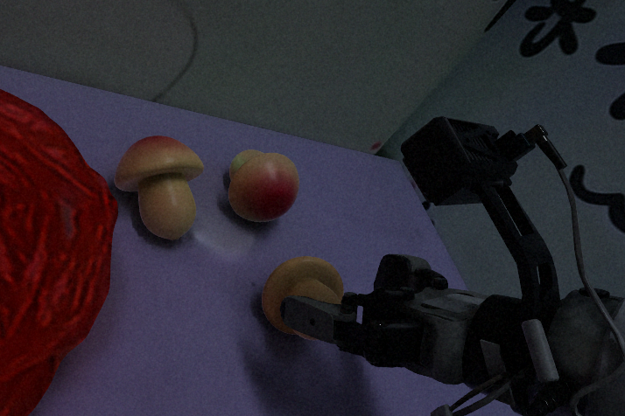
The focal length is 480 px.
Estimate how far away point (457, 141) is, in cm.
23.1
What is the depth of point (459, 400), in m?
0.23
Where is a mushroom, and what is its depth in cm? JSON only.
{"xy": [173, 210], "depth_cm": 35.0}
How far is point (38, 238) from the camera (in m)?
0.26
